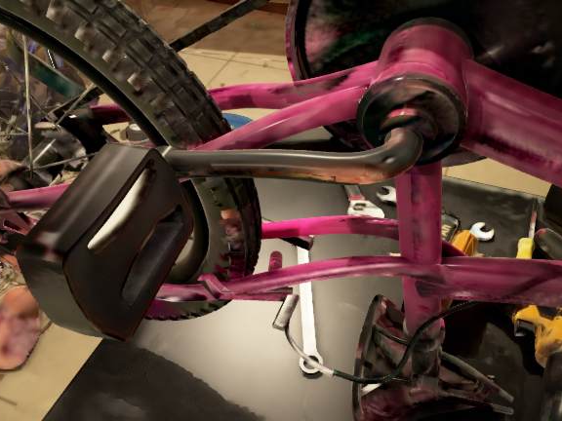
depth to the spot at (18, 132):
181.9 centimeters
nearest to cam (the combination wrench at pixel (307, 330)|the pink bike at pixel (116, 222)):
the pink bike
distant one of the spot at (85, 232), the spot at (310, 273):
the spot at (310, 273)
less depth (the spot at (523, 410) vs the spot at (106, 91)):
the spot at (106, 91)
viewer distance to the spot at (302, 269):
39.8 centimeters
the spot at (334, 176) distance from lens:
24.3 centimeters
